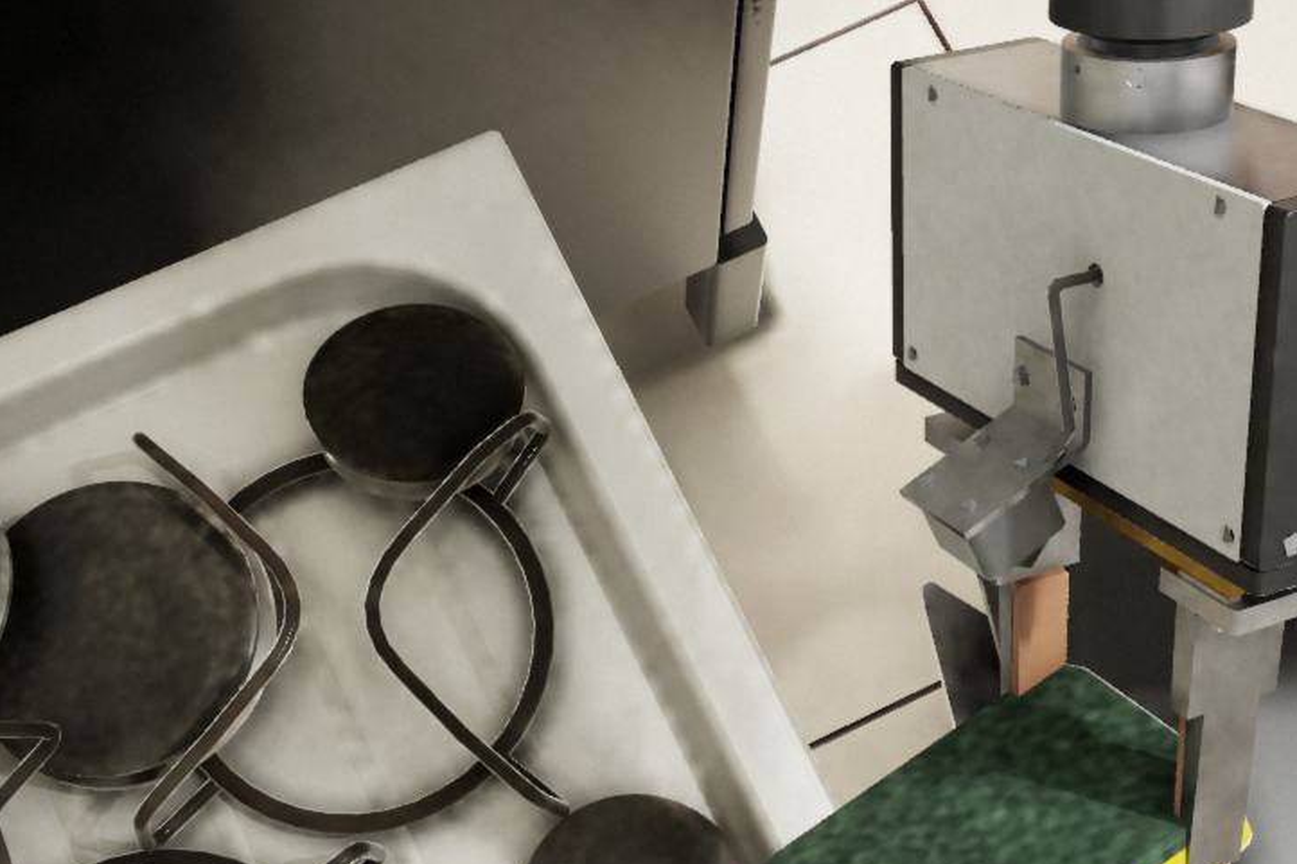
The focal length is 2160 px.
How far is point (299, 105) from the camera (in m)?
1.043
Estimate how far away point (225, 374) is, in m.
0.781
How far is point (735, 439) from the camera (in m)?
1.628
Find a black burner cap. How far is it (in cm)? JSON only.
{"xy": [441, 378], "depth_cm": 74.8}
